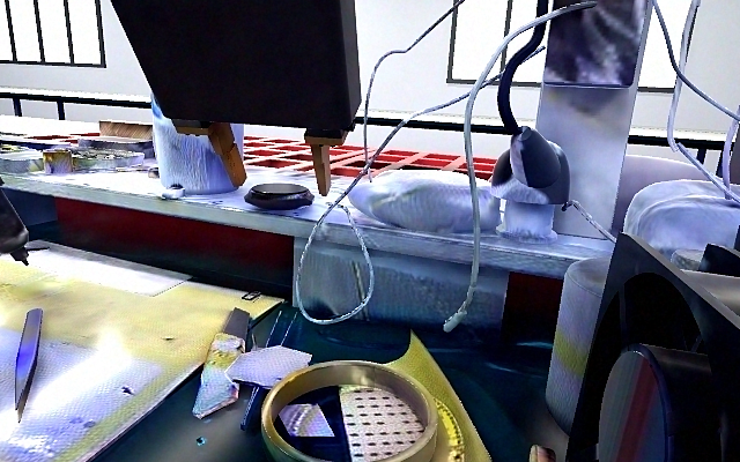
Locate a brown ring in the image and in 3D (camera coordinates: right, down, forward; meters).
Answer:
(343, 367), at (-0.015, 0.080, 0.288)

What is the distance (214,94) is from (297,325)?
0.172m

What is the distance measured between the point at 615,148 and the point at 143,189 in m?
0.379

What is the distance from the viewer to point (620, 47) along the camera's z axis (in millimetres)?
293

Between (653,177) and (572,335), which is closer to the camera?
(572,335)

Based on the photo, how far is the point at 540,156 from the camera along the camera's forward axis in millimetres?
289

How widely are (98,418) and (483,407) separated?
0.675ft

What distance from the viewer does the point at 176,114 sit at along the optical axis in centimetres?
34.4

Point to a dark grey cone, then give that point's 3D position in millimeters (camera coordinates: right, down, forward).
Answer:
(522, 170), at (92, -37, 299)

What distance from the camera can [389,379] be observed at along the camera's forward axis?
0.932 ft

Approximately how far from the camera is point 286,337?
336mm

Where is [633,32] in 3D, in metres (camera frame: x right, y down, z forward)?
(0.154, -0.116, 0.289)

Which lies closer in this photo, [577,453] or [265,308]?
[577,453]

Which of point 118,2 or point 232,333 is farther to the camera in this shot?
point 232,333

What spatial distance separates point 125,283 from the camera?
1.378ft

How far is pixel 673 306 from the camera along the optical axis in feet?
0.551

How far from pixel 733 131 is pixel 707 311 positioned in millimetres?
222

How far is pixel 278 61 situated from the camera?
0.294 metres

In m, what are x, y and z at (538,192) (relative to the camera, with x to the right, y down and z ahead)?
(0.105, -0.024, 0.310)
